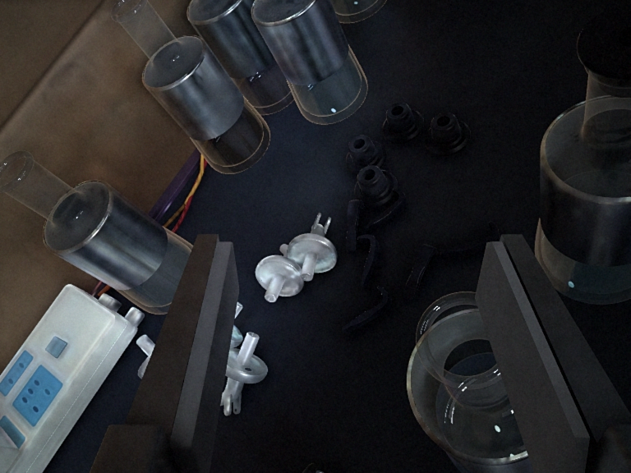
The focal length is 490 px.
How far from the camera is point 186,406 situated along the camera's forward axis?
0.07 m

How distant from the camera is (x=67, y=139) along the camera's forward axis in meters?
0.37

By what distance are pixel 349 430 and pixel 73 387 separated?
201 mm

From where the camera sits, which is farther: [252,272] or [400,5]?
[400,5]

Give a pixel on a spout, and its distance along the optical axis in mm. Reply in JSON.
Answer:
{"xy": [238, 361], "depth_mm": 315}

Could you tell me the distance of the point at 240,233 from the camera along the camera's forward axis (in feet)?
1.30

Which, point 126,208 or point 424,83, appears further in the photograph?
point 424,83

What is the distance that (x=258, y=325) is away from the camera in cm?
34.9

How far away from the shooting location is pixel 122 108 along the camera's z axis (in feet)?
1.31

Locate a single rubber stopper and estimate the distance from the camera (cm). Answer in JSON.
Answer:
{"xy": [401, 125], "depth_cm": 37.1}

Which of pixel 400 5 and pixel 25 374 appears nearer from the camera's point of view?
pixel 25 374

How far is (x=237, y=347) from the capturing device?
346mm

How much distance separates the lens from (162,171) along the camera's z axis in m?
0.45

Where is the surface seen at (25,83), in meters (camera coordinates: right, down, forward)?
(-0.199, -0.105, 0.337)

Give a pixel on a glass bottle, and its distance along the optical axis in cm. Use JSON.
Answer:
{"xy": [334, 97], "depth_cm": 39.3}

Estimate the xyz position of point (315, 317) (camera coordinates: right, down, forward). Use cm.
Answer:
(0.0, 5.5, 33.5)

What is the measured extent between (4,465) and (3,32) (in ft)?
0.93

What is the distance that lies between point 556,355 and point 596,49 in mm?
129

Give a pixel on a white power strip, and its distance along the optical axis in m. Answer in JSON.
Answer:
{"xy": [40, 411], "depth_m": 0.343}

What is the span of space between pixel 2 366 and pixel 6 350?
0.01 m

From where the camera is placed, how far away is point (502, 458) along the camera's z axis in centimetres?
16.4
